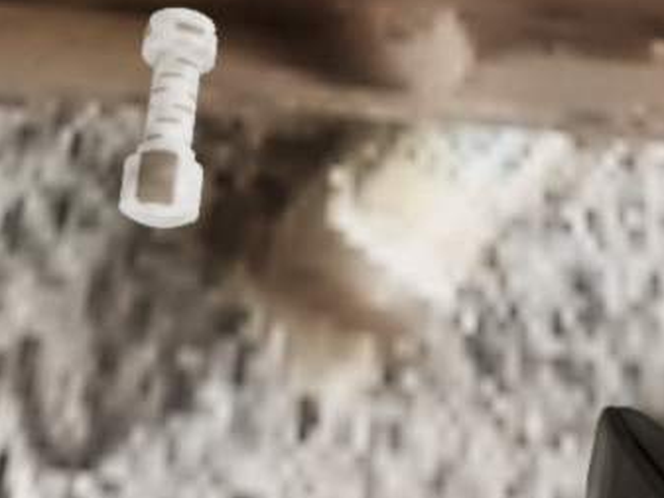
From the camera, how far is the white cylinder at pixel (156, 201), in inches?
9.0in.
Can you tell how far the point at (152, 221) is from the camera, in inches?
9.3in.
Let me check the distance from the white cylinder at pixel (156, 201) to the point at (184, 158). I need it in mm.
13mm.
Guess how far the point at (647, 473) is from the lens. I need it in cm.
8.4cm.
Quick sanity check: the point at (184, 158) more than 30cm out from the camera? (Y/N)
N.
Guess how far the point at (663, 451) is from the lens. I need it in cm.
8.9cm.
